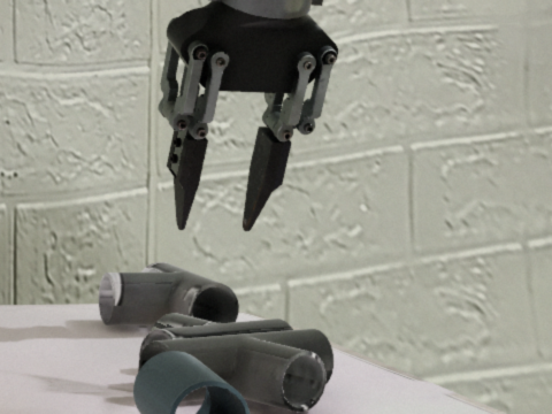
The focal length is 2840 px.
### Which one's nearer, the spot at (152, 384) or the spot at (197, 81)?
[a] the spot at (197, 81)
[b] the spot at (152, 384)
[b]

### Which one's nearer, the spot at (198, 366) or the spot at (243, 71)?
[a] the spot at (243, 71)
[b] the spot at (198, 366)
[b]

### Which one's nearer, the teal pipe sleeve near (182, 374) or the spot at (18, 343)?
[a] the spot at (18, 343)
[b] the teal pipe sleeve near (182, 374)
[b]

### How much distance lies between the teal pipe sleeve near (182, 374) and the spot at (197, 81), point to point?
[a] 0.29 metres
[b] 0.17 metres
[a]

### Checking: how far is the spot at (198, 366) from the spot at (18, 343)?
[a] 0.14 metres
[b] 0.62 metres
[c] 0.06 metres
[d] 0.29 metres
[d]

